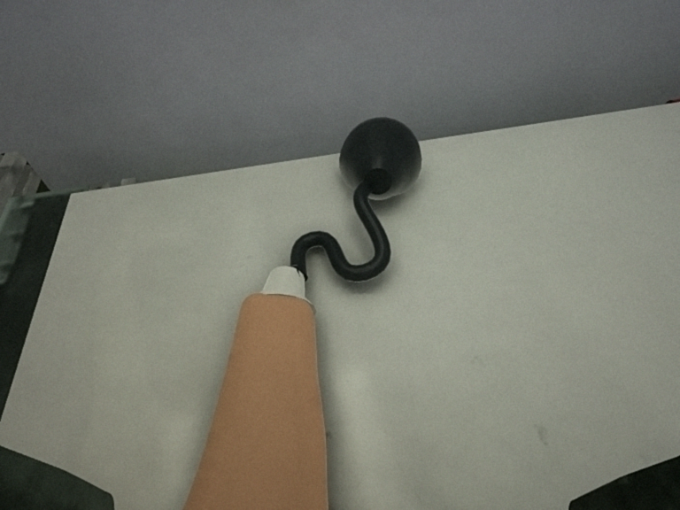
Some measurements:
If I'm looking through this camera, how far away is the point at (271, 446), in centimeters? Around 13.3 cm.
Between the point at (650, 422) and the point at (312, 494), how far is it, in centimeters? Estimated: 16.0 cm.
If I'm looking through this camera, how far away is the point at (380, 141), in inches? It's roughly 9.4 in from the lens.
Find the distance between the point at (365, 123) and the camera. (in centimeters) 25.2 cm or so.
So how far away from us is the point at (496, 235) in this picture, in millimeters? About 244 mm.
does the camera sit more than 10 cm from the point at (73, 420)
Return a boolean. True
